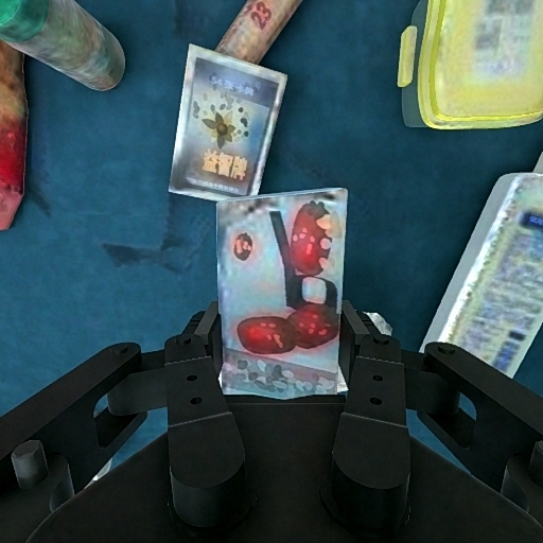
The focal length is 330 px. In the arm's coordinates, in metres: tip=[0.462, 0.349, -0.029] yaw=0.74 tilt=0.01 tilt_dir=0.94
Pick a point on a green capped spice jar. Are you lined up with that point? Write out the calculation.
Green capped spice jar: at (63, 37)
Where the gripper would land: (279, 309)
Offset right in the picture ≈ -0.110 m
Offset up in the picture ≈ 0.134 m
Picture right, in the arm's axes = (cos(yaw), sin(yaw)) = (cos(0.74), sin(0.74)) = (0.738, 0.674)
Picture up, in the arm's axes = (-sin(yaw), cos(yaw)) = (-0.674, 0.738)
Move = offset right · picture right + offset up · picture up = -0.110 · (0.738, 0.674) + 0.134 · (-0.674, 0.738) = (-0.171, 0.025) m
Target = tip + move = (0.462, 0.349) + (-0.171, 0.025) = (0.291, 0.374) m
Length of the move = √((-0.171)² + 0.025²) = 0.173 m
Lined up (within 0.02 m)? 0.173 ≥ 0.02, so no
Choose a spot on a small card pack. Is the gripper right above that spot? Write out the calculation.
Small card pack: at (223, 130)
Where the gripper would land: (279, 309)
Offset right in the picture ≈ -0.035 m
Offset up in the picture ≈ 0.094 m
Picture right, in the arm's axes = (cos(yaw), sin(yaw)) = (cos(0.74), sin(0.74)) = (0.738, 0.674)
Picture up, in the arm's axes = (-sin(yaw), cos(yaw)) = (-0.674, 0.738)
Move = offset right · picture right + offset up · picture up = -0.035 · (0.738, 0.674) + 0.094 · (-0.674, 0.738) = (-0.089, 0.046) m
Target = tip + move = (0.462, 0.349) + (-0.089, 0.046) = (0.373, 0.395) m
Length of the move = √((-0.089)² + 0.046²) = 0.100 m
Lined up (within 0.02 m)? 0.100 ≥ 0.02, so no
